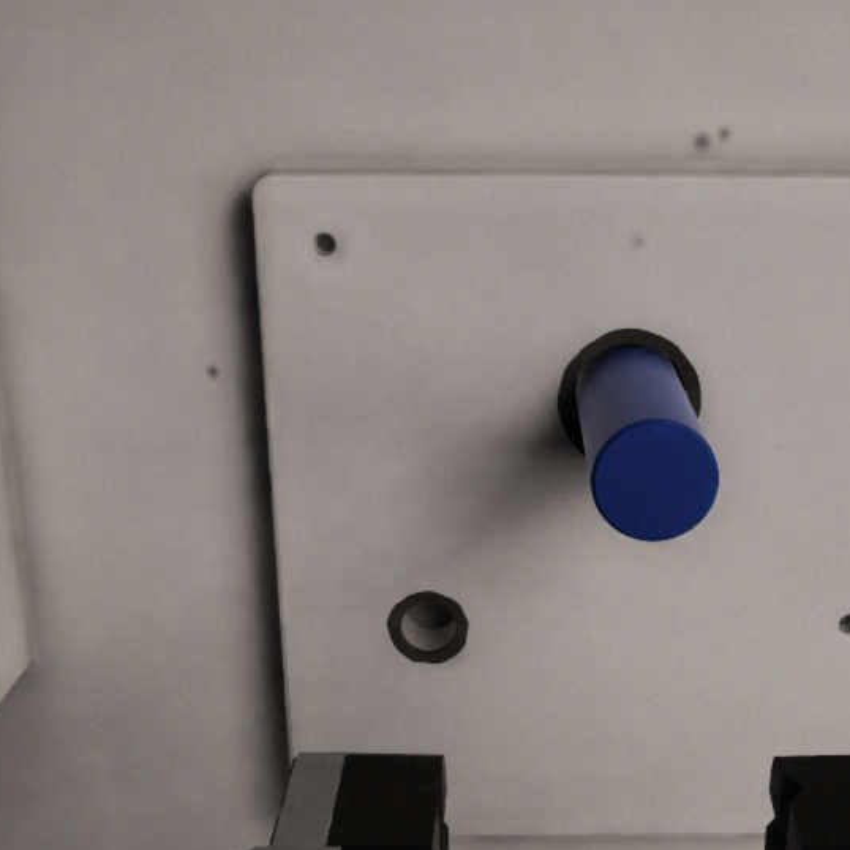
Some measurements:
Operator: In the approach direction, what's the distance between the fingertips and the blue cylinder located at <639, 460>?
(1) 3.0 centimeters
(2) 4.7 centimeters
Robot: 2
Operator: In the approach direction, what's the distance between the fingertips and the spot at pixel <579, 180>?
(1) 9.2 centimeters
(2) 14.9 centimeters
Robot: 1
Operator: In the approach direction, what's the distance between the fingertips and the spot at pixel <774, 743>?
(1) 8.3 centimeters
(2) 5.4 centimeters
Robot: 1
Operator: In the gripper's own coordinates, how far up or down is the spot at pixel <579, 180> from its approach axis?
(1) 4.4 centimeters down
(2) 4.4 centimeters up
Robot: 2
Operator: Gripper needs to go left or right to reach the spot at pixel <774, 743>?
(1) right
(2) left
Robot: 1
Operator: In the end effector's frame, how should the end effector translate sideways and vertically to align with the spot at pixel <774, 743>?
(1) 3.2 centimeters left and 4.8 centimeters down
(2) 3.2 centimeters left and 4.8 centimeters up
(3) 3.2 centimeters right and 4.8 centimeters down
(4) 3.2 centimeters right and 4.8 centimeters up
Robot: 3
